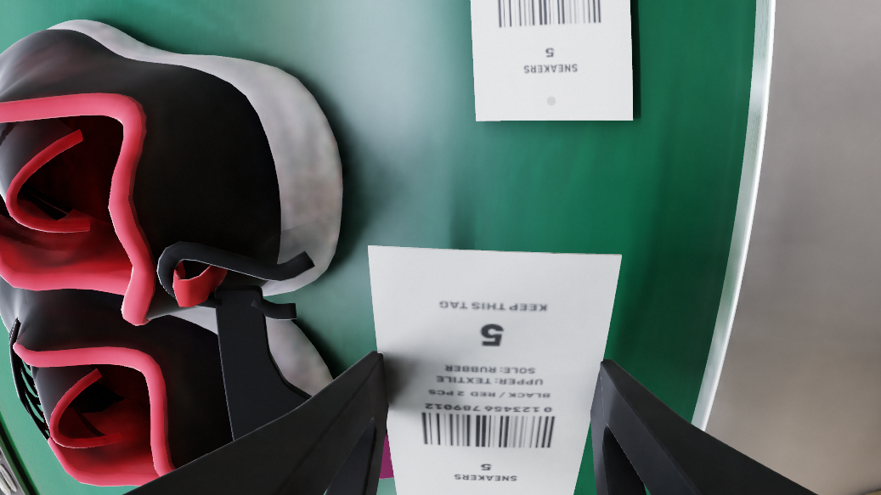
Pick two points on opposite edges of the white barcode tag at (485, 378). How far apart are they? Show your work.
Real span ≈ 4.5 cm
Endpoints: (385, 375), (596, 383)
Span in the image = √((596 - 385)² + (383 - 375)²) = 211 px
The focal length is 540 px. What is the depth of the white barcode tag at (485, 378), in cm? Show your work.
Distance from the camera = focal length × real span / span in the image = 540 × 4.5 / 211 = 11.5 cm
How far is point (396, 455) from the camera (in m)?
0.12
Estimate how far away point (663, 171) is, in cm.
14.9
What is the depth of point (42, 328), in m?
0.16
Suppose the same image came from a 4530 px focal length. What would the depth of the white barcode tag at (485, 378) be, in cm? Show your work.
Distance from the camera = focal length × real span / span in the image = 4530 × 4.5 / 211 = 96.6 cm
